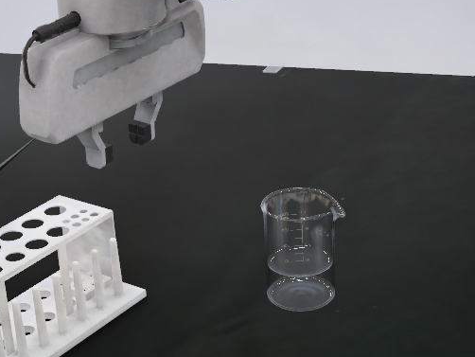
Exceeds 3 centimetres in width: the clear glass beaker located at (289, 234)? yes
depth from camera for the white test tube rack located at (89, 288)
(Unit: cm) 120.8 centimetres
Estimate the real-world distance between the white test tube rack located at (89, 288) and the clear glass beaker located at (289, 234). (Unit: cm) 20.7 centimetres
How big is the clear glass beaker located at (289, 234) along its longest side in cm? 11.6 centimetres
